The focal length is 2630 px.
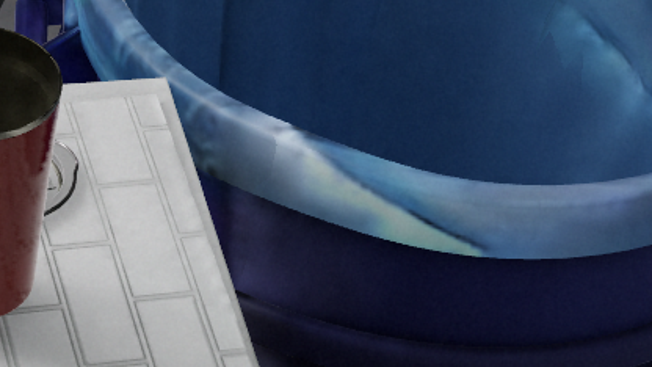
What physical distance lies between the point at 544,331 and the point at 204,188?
24.2cm

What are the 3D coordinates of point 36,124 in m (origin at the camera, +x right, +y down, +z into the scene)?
(-0.145, -0.029, 1.314)

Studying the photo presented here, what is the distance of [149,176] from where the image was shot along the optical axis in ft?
5.09

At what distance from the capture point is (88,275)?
1.48 metres

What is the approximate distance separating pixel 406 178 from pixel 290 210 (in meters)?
0.10

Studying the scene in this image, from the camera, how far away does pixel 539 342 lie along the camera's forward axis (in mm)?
1743

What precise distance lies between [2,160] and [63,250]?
0.607ft

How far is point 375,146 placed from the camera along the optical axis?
7.367 feet

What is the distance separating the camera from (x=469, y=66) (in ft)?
7.18

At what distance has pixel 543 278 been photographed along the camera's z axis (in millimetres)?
1699

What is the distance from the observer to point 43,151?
1.34 m

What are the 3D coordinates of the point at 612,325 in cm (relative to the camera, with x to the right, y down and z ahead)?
(18.9, 9.4, 175.5)

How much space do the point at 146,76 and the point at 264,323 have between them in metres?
0.18

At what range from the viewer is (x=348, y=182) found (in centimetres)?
164.1

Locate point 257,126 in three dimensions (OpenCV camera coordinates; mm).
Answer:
(-43, -36, 1655)

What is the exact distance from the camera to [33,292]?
1464 mm
